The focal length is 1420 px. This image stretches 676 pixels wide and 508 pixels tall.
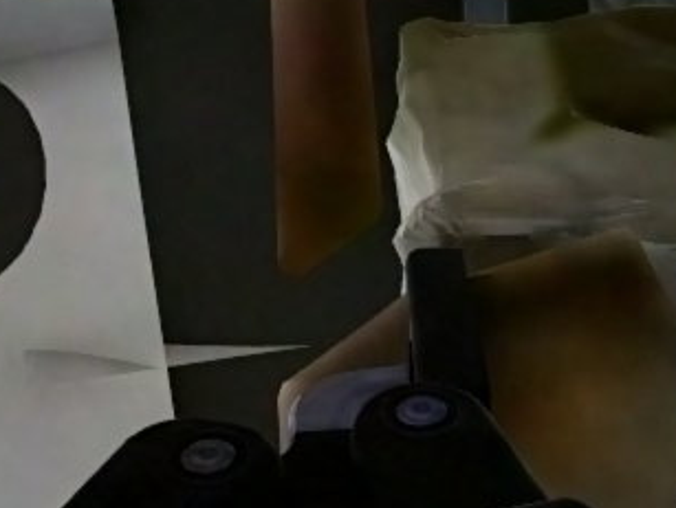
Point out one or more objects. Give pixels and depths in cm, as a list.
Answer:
- white paper [36,372]: 30.9 cm

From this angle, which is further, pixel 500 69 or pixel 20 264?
pixel 20 264

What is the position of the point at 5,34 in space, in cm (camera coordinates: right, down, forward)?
(-6.3, -4.2, 27.5)

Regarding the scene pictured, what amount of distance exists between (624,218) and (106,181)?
14.5 centimetres

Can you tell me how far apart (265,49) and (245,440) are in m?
0.171

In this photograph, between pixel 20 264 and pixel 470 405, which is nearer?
pixel 470 405

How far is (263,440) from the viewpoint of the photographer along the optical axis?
0.121 m

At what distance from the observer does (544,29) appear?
216 millimetres

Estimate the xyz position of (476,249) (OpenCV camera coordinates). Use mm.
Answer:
(18, -1, 180)

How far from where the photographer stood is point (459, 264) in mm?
159

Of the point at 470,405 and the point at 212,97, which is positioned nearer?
the point at 470,405

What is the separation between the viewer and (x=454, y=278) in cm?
15.6

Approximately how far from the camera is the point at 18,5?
268 millimetres

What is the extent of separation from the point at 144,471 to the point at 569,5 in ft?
0.575

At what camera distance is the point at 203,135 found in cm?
29.0

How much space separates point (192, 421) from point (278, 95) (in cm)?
3.6

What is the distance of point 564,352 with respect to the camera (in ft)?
0.527

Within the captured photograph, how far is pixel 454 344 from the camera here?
0.463 feet
